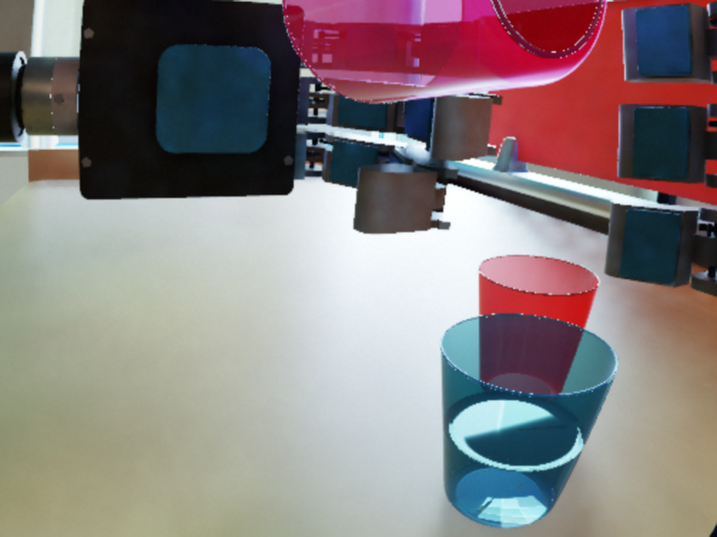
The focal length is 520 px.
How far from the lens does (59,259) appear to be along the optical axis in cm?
52.1

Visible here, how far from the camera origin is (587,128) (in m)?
0.830

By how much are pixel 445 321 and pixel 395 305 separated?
2.07 inches

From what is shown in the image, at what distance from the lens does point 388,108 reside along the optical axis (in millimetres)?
261

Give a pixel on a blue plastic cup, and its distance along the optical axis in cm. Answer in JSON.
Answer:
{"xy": [493, 399], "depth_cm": 18.7}

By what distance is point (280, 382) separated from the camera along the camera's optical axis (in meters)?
0.342

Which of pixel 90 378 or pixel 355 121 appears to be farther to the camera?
pixel 90 378

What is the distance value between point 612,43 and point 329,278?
626 mm

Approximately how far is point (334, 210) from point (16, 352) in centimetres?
59.0

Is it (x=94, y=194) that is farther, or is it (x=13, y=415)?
(x=13, y=415)

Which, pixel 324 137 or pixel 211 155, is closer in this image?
pixel 211 155

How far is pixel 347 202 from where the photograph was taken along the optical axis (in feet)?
3.000

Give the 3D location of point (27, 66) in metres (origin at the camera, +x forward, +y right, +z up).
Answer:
(0.205, -0.162, 0.090)

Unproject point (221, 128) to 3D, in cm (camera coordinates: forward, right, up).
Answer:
(24.6, -6.8, 6.8)

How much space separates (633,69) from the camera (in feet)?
0.473

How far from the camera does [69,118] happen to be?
0.716 ft

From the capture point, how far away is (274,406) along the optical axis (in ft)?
1.031
